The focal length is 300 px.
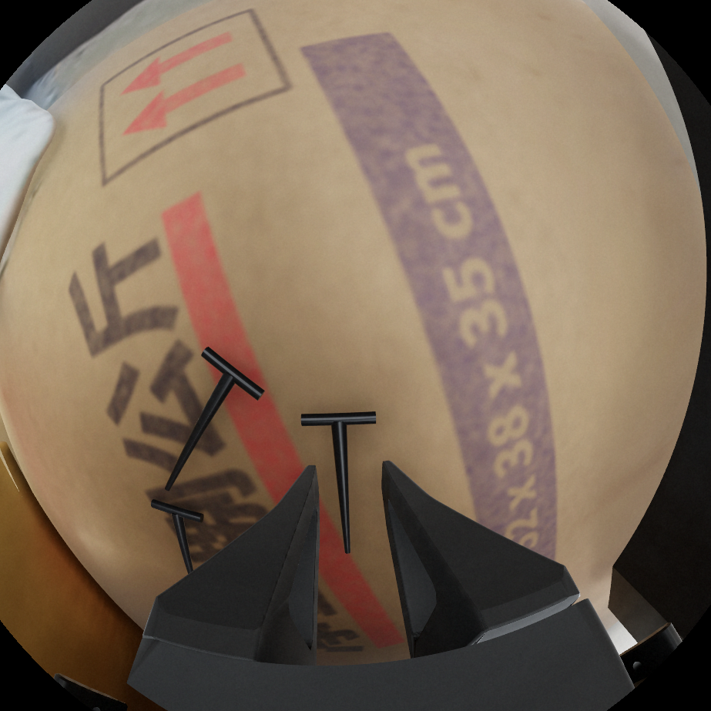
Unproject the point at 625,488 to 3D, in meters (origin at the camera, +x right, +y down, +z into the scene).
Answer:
(0.190, 0.093, 0.137)

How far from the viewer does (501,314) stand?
114 millimetres

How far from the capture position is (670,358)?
126 mm

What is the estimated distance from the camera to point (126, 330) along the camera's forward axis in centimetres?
10.4

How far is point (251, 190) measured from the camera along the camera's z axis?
0.101 meters

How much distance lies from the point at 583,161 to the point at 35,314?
0.311 metres

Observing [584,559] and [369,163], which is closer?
[369,163]

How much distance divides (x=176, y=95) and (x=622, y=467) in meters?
0.331

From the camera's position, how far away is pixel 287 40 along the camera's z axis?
8.9 cm

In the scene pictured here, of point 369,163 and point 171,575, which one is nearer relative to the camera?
point 369,163

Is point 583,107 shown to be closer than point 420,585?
No

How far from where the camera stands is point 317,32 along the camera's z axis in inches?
3.49

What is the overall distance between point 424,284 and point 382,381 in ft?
0.132

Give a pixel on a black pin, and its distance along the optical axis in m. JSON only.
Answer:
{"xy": [228, 369], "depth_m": 0.105}

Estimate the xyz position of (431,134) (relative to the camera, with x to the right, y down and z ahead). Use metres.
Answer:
(0.033, -0.093, 0.101)

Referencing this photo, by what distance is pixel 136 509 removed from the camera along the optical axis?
0.116 m

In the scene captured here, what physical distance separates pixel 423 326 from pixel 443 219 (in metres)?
0.043

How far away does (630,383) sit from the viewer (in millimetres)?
125
